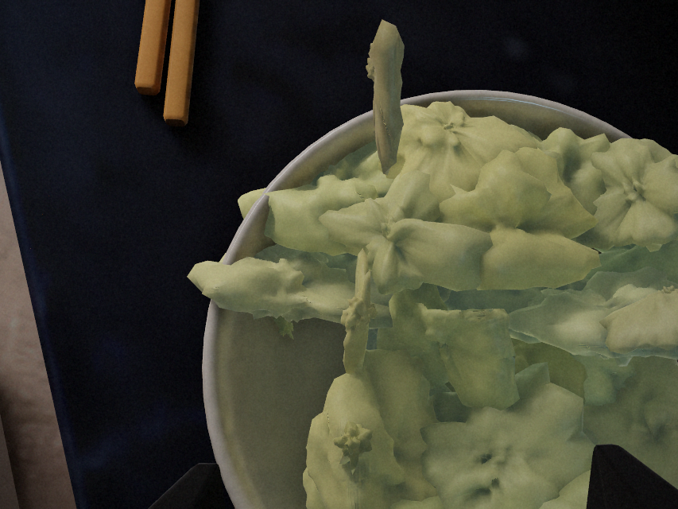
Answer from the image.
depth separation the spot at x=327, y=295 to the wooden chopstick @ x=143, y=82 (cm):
6.0
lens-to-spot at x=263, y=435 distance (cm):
21.4
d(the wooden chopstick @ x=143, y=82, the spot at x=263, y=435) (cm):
10.9
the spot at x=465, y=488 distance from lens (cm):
18.2
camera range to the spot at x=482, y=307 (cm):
19.9
